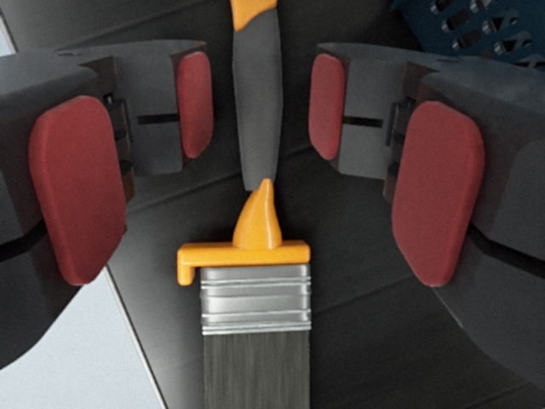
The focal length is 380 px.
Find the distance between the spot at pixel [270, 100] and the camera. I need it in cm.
~16.7 cm
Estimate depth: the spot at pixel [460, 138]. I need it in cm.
~6.4 cm
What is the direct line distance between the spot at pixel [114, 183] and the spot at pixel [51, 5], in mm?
~137 mm
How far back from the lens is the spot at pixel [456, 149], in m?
~0.065 m
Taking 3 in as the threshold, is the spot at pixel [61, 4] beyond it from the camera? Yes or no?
yes
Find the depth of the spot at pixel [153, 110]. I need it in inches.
~4.7 in
